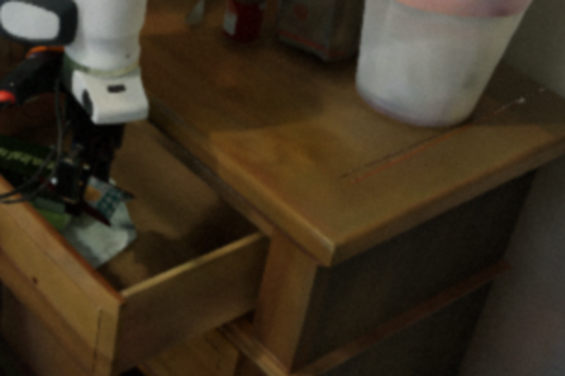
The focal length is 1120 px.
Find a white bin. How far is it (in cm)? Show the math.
Location: (426, 75)
Endpoints: (359, 48), (492, 71)
Span in the image = √((492 - 359)² + (71 - 48)²) = 135 px
Real span ≈ 16.3 cm
Depth = focal length · real span / span in the image = 1120 · 16.3 / 135 = 135.2 cm
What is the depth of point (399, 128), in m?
1.398
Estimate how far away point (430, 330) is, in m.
1.629
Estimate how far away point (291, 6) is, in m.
1.503
